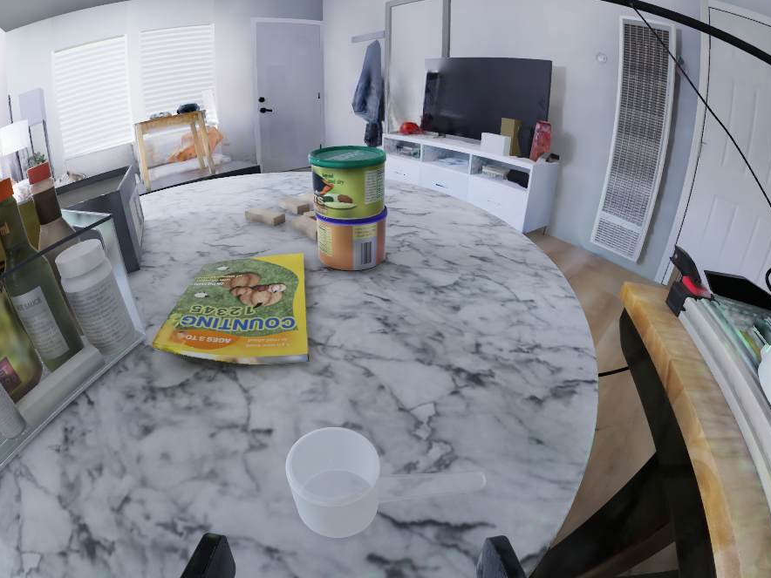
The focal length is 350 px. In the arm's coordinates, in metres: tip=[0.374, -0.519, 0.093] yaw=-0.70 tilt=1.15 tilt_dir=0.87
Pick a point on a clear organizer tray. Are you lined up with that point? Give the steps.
Clear organizer tray: at (25, 363)
Going straight down, the gripper lands at: (356, 572)
Offset right in the image: about -0.247 m
Offset up in the image: about 0.074 m
Image right, in the arm's axes = (cos(yaw), sin(yaw)) = (cos(-0.70), sin(-0.70)) = (0.765, -0.644)
Image up, in the arm's axes = (-sin(yaw), cos(yaw)) = (0.644, 0.765)
Move = offset right * image right + offset up * image up = -0.247 * (0.765, -0.644) + 0.074 * (0.644, 0.765) = (-0.141, 0.216) m
New position = tip + move = (0.374, -0.519) + (-0.141, 0.216) = (0.233, -0.303) m
Length of the move = sqrt((-0.141)^2 + 0.216^2) = 0.258 m
Lined up (within 0.02 m)? 0.258 >= 0.02, so no
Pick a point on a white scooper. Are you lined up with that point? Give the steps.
White scooper: at (336, 462)
Going straight down, the gripper lands at: (356, 572)
Offset right in the image: about -0.008 m
Offset up in the image: about 0.043 m
Image right, in the arm's axes = (cos(yaw), sin(yaw)) = (cos(-0.70), sin(-0.70)) = (0.765, -0.644)
Image up, in the arm's axes = (-sin(yaw), cos(yaw)) = (0.644, 0.765)
Move = offset right * image right + offset up * image up = -0.008 * (0.765, -0.644) + 0.043 * (0.644, 0.765) = (0.022, 0.038) m
New position = tip + move = (0.374, -0.519) + (0.022, 0.038) = (0.396, -0.481) m
Length of the move = sqrt(0.022^2 + 0.038^2) = 0.044 m
Lined up (within 0.02 m)? 0.044 >= 0.02, so no
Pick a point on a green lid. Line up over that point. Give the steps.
Green lid: at (338, 153)
Going straight down, the gripper lands at: (356, 572)
Offset right in the image: about -0.024 m
Offset up in the image: about 0.364 m
Image right, in the arm's axes = (cos(yaw), sin(yaw)) = (cos(-0.70), sin(-0.70)) = (0.765, -0.644)
Image up, in the arm's axes = (-sin(yaw), cos(yaw)) = (0.644, 0.765)
Move = offset right * image right + offset up * image up = -0.024 * (0.765, -0.644) + 0.364 * (0.644, 0.765) = (0.216, 0.294) m
New position = tip + move = (0.374, -0.519) + (0.216, 0.294) = (0.590, -0.225) m
Length of the move = sqrt(0.216^2 + 0.294^2) = 0.365 m
Lined up already (within 0.02 m)? 0.365 >= 0.02, so no
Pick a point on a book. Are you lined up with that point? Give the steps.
Book: at (211, 316)
Going straight down, the gripper lands at: (356, 572)
Offset right in the image: about -0.137 m
Offset up in the image: about 0.204 m
Image right, in the arm's axes = (cos(yaw), sin(yaw)) = (cos(-0.70), sin(-0.70)) = (0.765, -0.644)
Image up, in the arm's axes = (-sin(yaw), cos(yaw)) = (0.644, 0.765)
Move = offset right * image right + offset up * image up = -0.137 * (0.765, -0.644) + 0.204 * (0.644, 0.765) = (0.027, 0.244) m
New position = tip + move = (0.374, -0.519) + (0.027, 0.244) = (0.401, -0.275) m
Length of the move = sqrt(0.027^2 + 0.244^2) = 0.245 m
Lined up (within 0.02 m)? 0.245 >= 0.02, so no
